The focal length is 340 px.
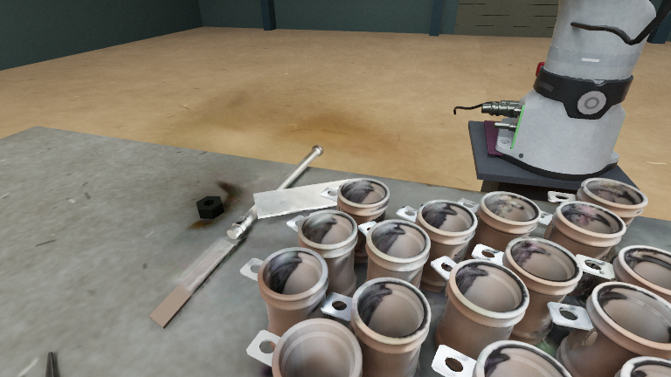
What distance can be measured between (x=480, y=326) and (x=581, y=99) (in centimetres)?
39.8

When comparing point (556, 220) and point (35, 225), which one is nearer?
point (556, 220)

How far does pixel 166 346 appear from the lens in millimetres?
310

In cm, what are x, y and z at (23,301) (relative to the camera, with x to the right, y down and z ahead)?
(-32.8, 11.9, 35.6)

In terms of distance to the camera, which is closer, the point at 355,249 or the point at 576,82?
the point at 355,249

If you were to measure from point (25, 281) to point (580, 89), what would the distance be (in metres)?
0.74

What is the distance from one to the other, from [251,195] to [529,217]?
0.37 meters

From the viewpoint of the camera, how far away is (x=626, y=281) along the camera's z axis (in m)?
0.27

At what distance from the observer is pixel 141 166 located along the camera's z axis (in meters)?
0.60

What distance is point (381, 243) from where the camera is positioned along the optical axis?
33.5cm

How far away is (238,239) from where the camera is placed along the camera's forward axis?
1.424 ft

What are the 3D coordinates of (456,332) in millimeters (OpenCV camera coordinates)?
(97, 115, 271)

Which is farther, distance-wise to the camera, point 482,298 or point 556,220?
point 556,220

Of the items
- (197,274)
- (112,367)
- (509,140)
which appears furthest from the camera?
(509,140)

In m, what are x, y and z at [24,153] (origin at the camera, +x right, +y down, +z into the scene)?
(-0.603, -0.069, 0.656)

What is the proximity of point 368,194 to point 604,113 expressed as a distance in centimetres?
37.2

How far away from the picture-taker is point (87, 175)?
22.76 inches

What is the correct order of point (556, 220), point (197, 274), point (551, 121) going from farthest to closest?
point (551, 121)
point (197, 274)
point (556, 220)

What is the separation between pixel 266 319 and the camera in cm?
33.3

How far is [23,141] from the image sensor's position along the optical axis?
27.63 inches

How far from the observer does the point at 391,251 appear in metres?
0.34

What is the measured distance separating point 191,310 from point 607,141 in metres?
0.62

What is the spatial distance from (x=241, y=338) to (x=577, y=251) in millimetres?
330
